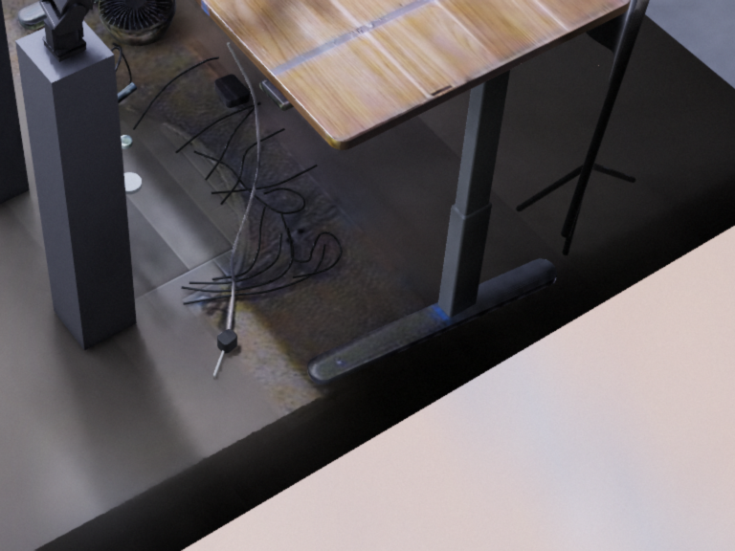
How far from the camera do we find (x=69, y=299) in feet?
12.901

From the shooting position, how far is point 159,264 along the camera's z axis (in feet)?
13.754

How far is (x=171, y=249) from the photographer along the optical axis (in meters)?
4.224

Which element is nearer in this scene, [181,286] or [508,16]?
[508,16]

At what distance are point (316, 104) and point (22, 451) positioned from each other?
1.092m

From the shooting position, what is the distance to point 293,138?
4.474 metres

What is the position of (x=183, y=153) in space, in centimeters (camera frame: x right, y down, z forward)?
(-46.5, -30.8, 442.2)

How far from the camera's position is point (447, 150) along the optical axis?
4474mm

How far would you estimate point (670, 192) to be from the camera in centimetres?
442.3

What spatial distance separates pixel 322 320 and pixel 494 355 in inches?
16.03

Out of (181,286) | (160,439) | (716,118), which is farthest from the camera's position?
(716,118)

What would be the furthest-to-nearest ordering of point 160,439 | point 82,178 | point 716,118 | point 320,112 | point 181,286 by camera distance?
point 716,118, point 181,286, point 160,439, point 82,178, point 320,112

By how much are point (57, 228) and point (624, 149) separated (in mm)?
1538

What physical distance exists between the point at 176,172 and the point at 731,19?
4.875 feet

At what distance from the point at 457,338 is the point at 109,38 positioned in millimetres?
1318

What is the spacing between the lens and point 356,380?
13.154 ft

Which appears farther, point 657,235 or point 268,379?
point 657,235

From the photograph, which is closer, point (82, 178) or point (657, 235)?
point (82, 178)

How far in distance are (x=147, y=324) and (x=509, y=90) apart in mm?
1200

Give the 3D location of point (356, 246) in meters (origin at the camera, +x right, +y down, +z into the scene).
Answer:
(-0.027, -0.071, 4.260)

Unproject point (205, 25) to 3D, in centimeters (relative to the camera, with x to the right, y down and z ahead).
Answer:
(-43.7, -67.4, 471.9)

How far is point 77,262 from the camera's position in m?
3.777

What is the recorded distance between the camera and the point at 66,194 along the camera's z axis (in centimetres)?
360.1
